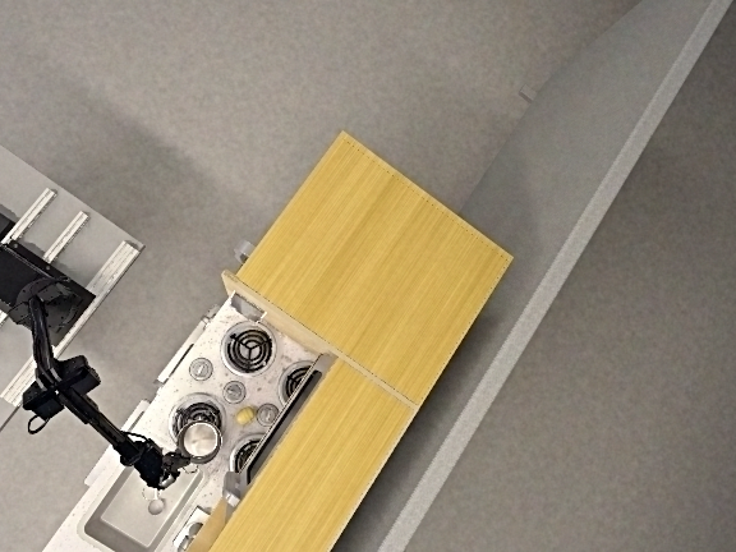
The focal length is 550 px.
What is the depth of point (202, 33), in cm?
199.4
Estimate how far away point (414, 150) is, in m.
2.09
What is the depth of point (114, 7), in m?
1.95
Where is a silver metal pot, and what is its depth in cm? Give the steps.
Location: (206, 436)
Edges: (186, 425), (212, 459)
Apparent size = sqrt((212 - 186)**2 + (459 - 425)**2) = 43 px
True size ~ 9.8 cm
Distance from the camera = focal length * true size / apparent size = 550 * 9.8 / 43 = 125.3 cm
